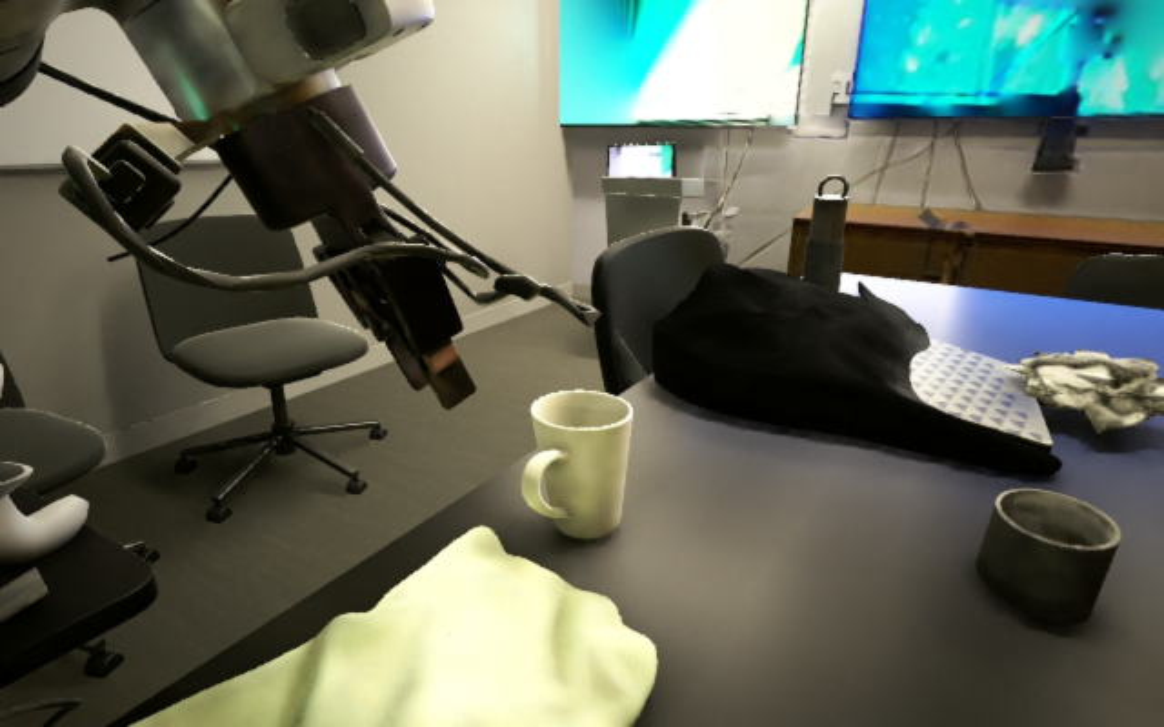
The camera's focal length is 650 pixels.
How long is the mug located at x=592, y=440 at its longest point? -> I'd put the mug located at x=592, y=440 at 125 mm.
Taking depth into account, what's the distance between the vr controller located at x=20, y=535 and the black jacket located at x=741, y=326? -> 742 mm or so.
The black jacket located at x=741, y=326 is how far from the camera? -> 862 mm, roughly.
